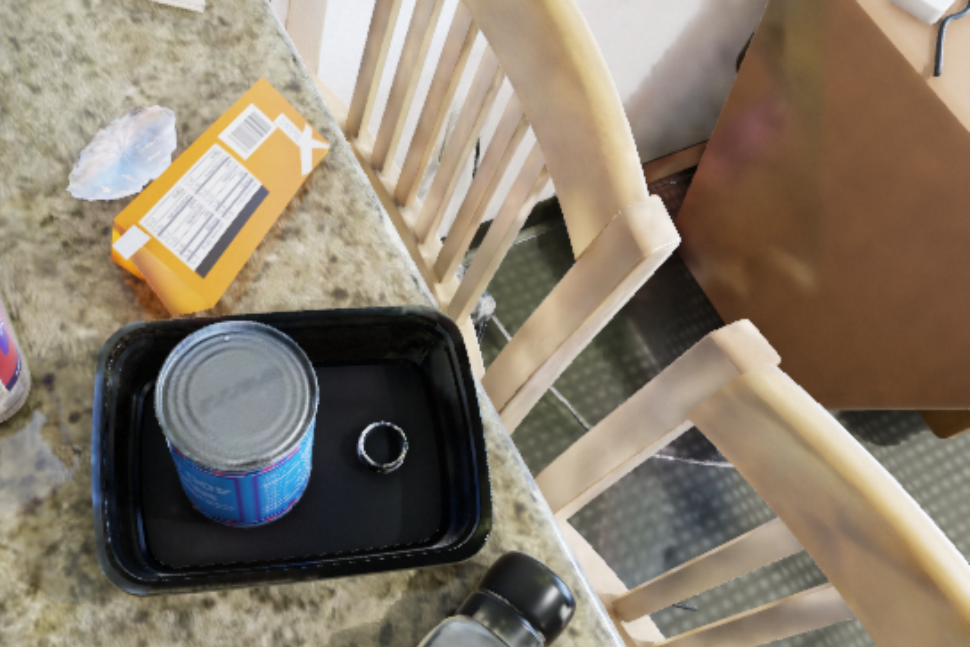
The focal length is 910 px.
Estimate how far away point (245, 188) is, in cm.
56.4
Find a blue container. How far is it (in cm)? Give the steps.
Position in the image: (254, 475)
Endpoints: (160, 425), (313, 425)
Size in pixels = 313 - 160 = 153 px
Actual size: about 6.9 cm
Distance = focal length * actual size / size in pixels = 910 * 6.9 / 153 = 41.0 cm
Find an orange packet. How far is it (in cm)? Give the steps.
Position in the image: (172, 245)
Endpoints: (115, 262), (276, 91)
Size in pixels = sqrt((276 - 115)^2 + (262 - 91)^2) = 235 px
Actual size: about 14.9 cm
Distance = focal length * actual size / size in pixels = 910 * 14.9 / 235 = 57.7 cm
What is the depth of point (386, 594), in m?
0.506
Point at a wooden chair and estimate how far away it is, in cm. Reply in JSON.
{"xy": [521, 49], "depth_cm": 63.3}
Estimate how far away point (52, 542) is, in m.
0.496
